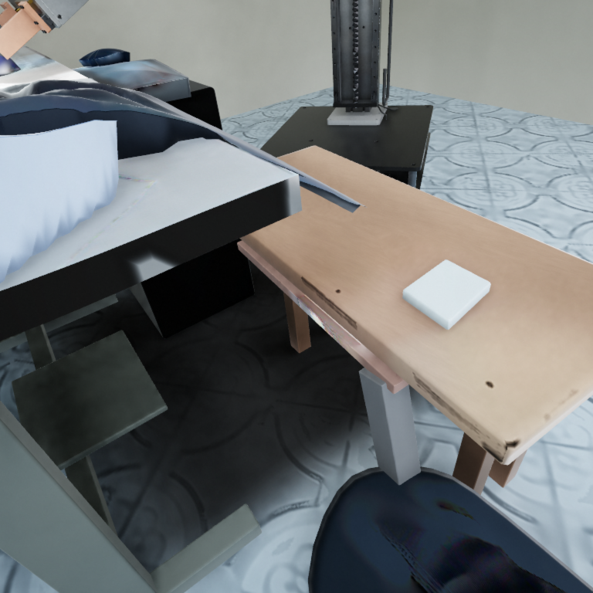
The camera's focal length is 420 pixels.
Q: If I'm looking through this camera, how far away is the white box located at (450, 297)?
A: ~49.1 cm
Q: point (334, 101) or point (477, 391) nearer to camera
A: Point (477, 391)
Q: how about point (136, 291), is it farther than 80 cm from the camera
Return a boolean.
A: True
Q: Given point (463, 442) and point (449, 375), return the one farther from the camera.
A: Point (463, 442)
